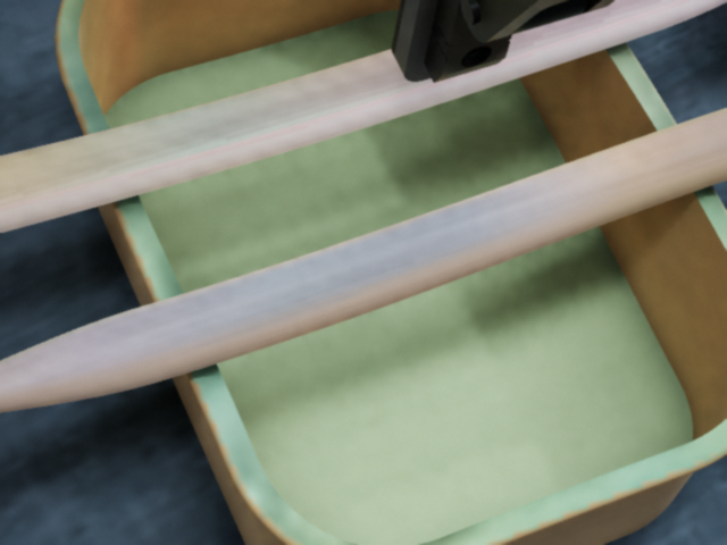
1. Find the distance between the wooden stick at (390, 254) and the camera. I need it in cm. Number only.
39.2
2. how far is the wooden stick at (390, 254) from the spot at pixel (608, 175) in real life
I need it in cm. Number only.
5.1
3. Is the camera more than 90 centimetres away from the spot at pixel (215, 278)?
nope
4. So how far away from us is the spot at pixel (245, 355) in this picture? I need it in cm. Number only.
45.0
